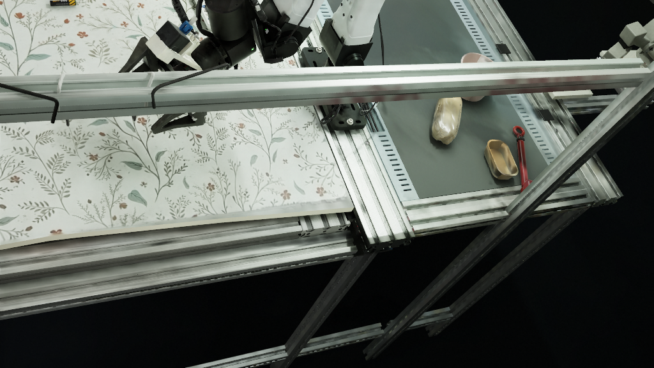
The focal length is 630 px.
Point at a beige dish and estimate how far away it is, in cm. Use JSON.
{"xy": [498, 158], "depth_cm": 123.6}
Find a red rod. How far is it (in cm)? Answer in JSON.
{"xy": [525, 180], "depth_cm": 121.3}
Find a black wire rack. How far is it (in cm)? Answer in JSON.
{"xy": [172, 82], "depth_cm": 59.4}
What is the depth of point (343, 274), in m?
1.22
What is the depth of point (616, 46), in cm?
131.7
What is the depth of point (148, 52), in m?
0.93
